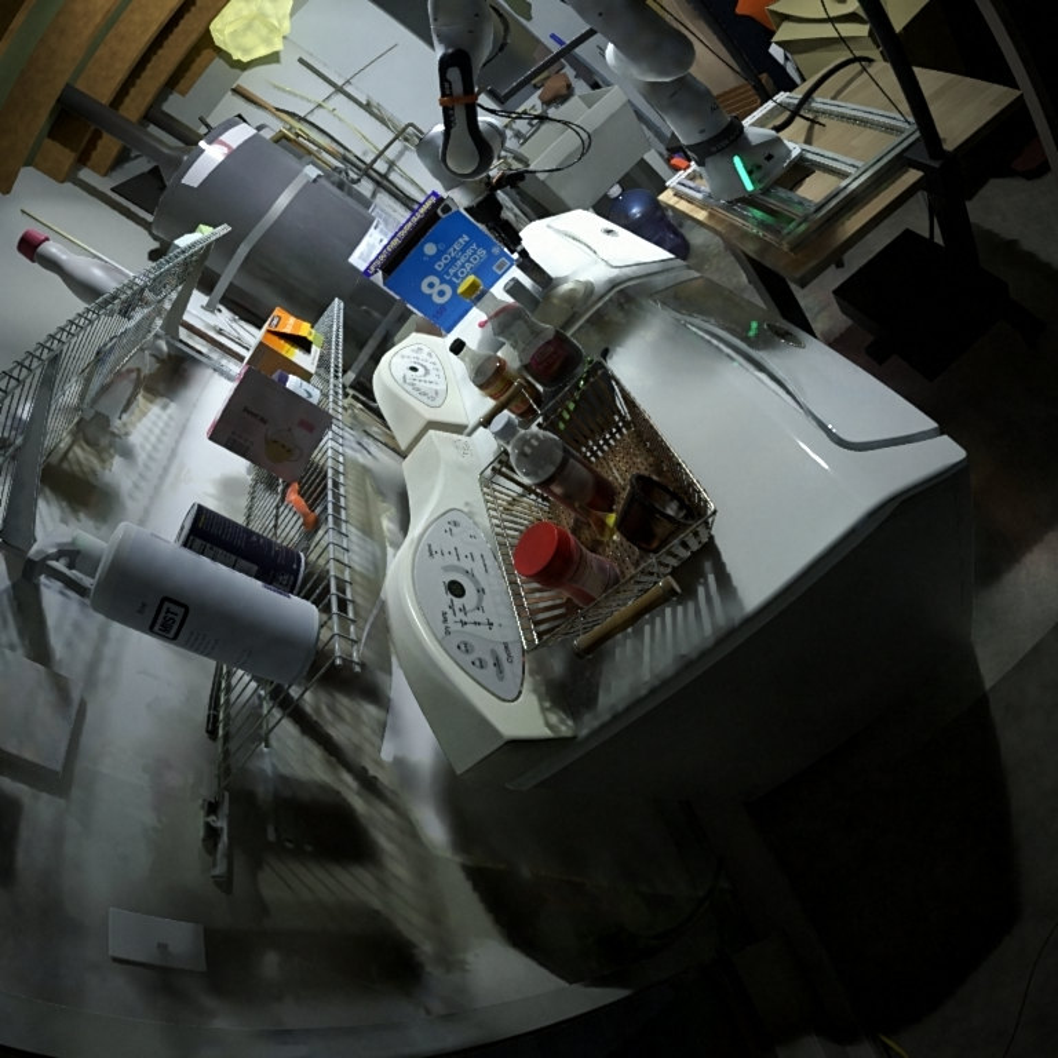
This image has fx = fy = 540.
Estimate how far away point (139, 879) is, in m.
0.373
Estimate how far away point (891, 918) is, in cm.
79.9
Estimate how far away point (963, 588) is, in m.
0.712
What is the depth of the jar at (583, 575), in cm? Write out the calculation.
Actual span ~ 5.6 cm
Edges: (571, 597), (595, 555)
Span in pixels = sqrt((595 - 571)**2 + (597 - 555)**2) = 48 px
Depth = focal length * actual span / span in pixels = 540 * 5.6 / 48 = 63.0 cm
